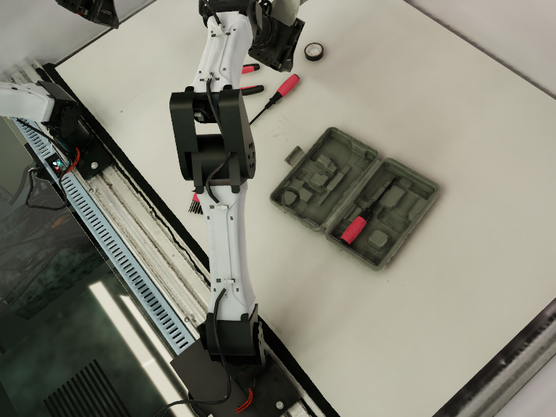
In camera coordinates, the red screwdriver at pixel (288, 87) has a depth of 44 inches.
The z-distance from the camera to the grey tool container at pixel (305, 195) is 39 inches.
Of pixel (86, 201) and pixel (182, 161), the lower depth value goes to pixel (182, 161).
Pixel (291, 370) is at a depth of 34 inches.
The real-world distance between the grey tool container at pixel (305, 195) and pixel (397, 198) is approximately 7 inches.
